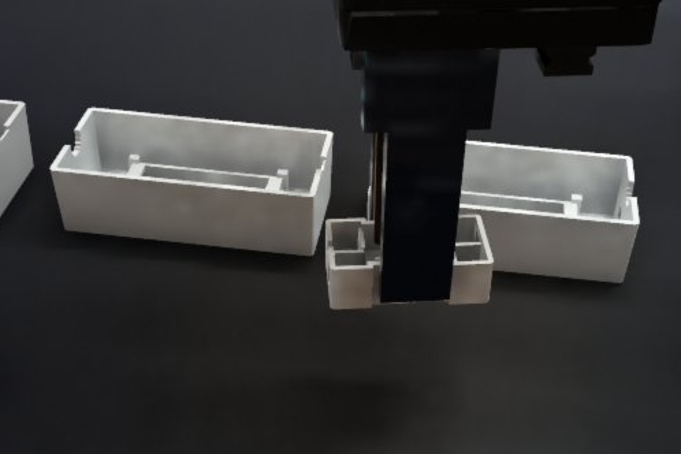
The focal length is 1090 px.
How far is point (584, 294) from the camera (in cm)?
32.1
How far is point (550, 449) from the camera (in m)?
0.273
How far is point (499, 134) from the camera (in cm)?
38.7
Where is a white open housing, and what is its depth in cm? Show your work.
Position in the image: (134, 167)
Opposite edges: (50, 166), (329, 194)
Span in pixels = √((329 − 50)² + (194 − 166)²) = 280 px
Actual span ≈ 8.2 cm
Distance = focal length × actual span ÷ span in pixels = 1090 × 8.2 ÷ 280 = 31.9 cm
